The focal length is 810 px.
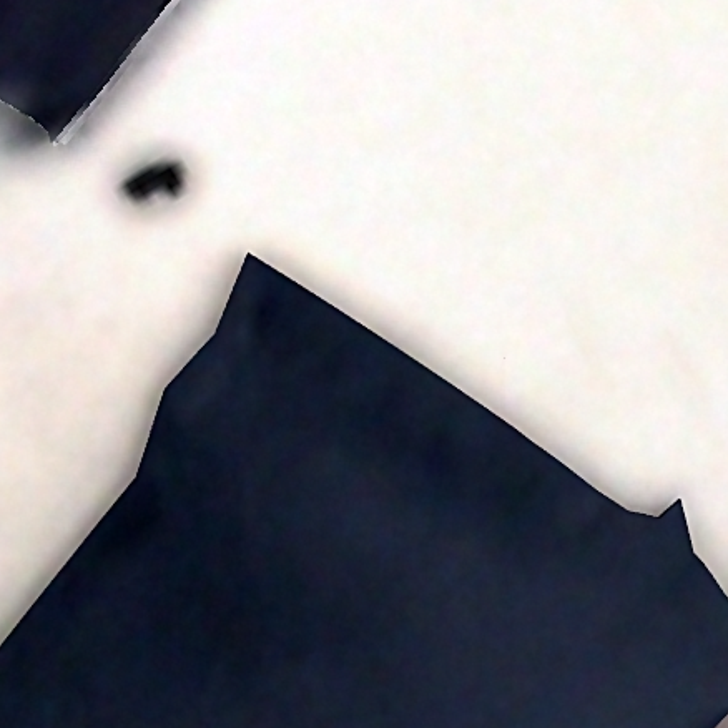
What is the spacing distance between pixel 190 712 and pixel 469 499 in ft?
0.27

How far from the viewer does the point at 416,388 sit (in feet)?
0.61

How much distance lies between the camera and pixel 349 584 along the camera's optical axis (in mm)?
180

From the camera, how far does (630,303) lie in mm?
197

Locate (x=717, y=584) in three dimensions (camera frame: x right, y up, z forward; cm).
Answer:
(9.9, -5.7, 20.5)

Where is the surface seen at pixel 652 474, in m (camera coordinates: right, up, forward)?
(0.076, -0.027, 0.202)

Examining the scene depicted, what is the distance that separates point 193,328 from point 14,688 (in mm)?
99

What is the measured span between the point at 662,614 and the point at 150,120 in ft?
0.58

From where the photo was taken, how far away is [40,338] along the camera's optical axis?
0.18m

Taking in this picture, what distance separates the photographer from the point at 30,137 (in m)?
0.17

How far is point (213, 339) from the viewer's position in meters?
0.18

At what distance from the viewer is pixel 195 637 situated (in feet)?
0.57

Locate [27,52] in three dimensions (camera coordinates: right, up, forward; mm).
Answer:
(-68, 67, 153)

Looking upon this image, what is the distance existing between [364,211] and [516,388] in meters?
0.06

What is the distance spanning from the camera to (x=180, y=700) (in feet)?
0.57

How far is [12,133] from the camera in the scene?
6.73 inches

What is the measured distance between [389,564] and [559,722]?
6.5cm
